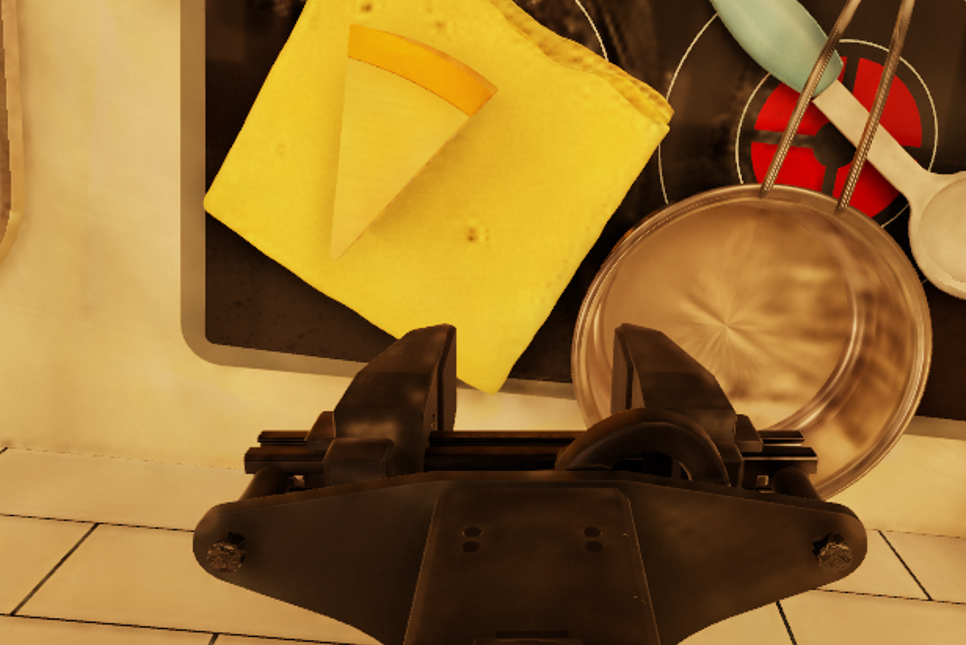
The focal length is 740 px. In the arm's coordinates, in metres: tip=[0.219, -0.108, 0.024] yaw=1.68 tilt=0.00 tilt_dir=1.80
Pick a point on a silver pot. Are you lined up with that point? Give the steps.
Silver pot: at (704, 275)
Where the gripper would land: (532, 309)
Gap right in the image ~ 0.054 m
Gap up in the image ~ 0.008 m
Image right, in the arm's axes = (cos(yaw), sin(yaw)) = (cos(1.68), sin(1.68)) = (-0.109, 0.994)
Image up, in the arm's axes = (-sin(yaw), cos(yaw)) = (-0.994, -0.109)
Move = gap right * image right + gap up * image up = 0.054 * (-0.109, 0.994) + 0.008 * (-0.994, -0.109) = (-0.014, 0.053) m
Goal = tip + move = (0.219, -0.108) + (-0.014, 0.053) = (0.205, -0.055) m
Length of the move = sqrt((-0.014)**2 + 0.053**2) = 0.055 m
Lined up (within 0.02 m)? 0.055 >= 0.02, so no
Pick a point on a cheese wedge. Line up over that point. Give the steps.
Cheese wedge: at (381, 135)
Where the gripper would land: (532, 309)
Gap right in the image ~ -0.035 m
Gap up in the image ~ 0.055 m
Image right, in the arm's axes = (cos(yaw), sin(yaw)) = (cos(1.68), sin(1.68)) = (-0.109, 0.994)
Image up, in the arm's axes = (-sin(yaw), cos(yaw)) = (-0.994, -0.109)
Move = gap right * image right + gap up * image up = -0.035 * (-0.109, 0.994) + 0.055 * (-0.994, -0.109) = (-0.051, -0.041) m
Goal = tip + move = (0.219, -0.108) + (-0.051, -0.041) = (0.168, -0.149) m
Length of the move = sqrt((-0.051)**2 + (-0.041)**2) = 0.065 m
Lined up already (within 0.02 m)? 0.065 >= 0.02, so no
